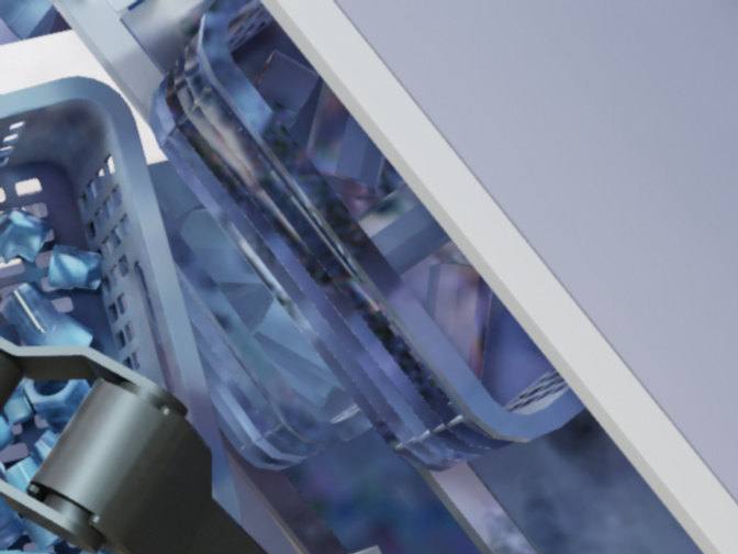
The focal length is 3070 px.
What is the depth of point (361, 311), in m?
1.816
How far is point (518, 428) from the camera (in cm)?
175.2
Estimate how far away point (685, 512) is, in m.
1.567
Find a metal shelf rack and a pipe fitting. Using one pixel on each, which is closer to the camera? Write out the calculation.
Metal shelf rack: pixel (640, 429), depth ≈ 156.5 cm
Pipe fitting: pixel (15, 241), depth ≈ 199.0 cm
Depths: 156.5 < 199.0
Closer to the camera: metal shelf rack
